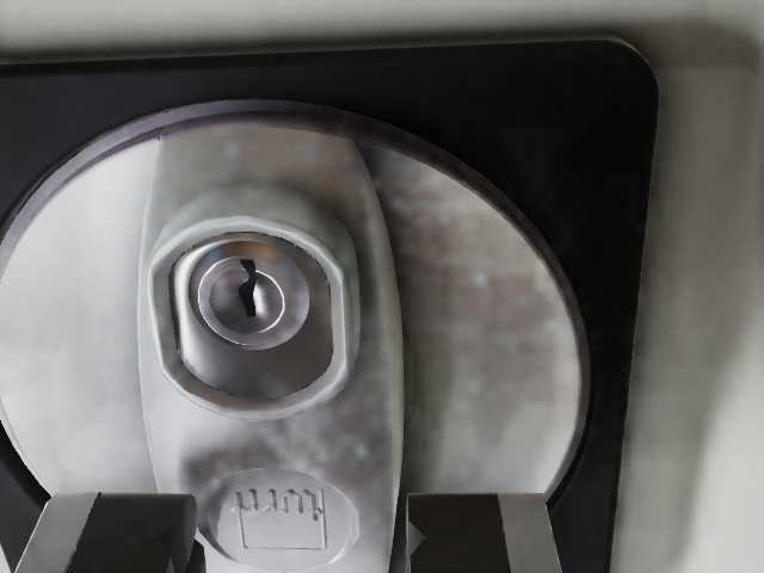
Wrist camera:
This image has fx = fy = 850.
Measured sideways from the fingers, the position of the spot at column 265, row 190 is 0.3 cm to the left.
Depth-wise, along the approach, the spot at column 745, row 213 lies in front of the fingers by 1.8 cm.
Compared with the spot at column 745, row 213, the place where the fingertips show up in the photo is lower.
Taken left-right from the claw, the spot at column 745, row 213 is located 5.0 cm to the right.
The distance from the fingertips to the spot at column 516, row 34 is 5.9 cm.
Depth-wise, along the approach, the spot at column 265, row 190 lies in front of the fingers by 0.8 cm.
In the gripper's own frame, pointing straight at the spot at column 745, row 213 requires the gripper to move up.
